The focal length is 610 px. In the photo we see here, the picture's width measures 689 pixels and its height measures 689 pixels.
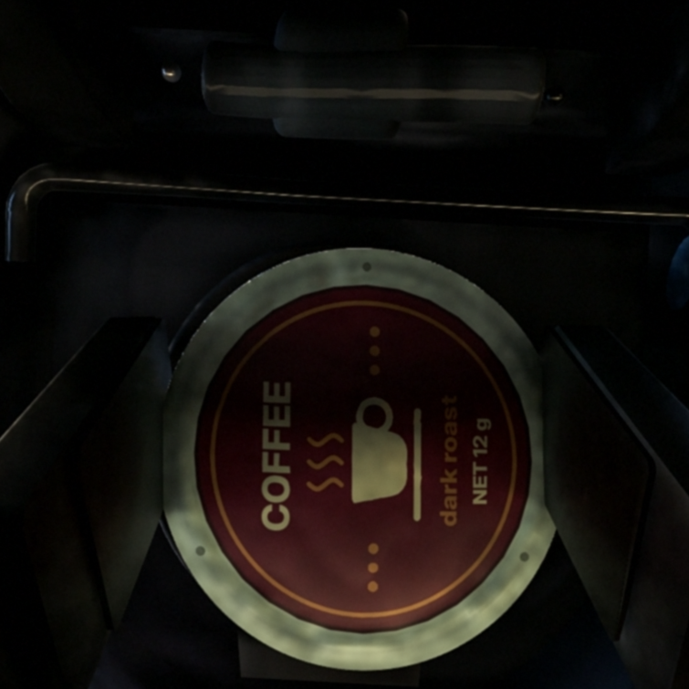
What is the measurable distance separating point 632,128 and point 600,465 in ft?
0.20

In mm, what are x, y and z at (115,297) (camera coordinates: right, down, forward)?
(-39, -8, 105)

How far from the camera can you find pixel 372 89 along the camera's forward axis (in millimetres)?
83

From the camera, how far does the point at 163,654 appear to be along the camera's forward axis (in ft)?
0.34

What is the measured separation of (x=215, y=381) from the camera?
0.07 metres

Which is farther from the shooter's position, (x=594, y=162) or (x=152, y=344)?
(x=594, y=162)

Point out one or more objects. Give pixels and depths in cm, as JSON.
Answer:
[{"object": "coffee pod", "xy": [306, 455], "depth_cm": 7.4}]

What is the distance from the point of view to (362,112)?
0.09 metres

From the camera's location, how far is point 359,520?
7.4 centimetres

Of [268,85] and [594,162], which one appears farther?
[594,162]

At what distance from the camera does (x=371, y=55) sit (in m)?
0.08

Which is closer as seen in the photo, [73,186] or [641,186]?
[73,186]

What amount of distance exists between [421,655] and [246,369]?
0.04m

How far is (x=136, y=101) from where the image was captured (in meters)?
0.12

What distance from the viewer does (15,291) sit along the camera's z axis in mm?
98

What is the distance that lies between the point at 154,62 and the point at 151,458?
0.07m

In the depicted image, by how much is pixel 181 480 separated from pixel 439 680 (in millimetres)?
61

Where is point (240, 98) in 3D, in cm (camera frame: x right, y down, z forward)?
(-1.4, -3.3, 8.3)
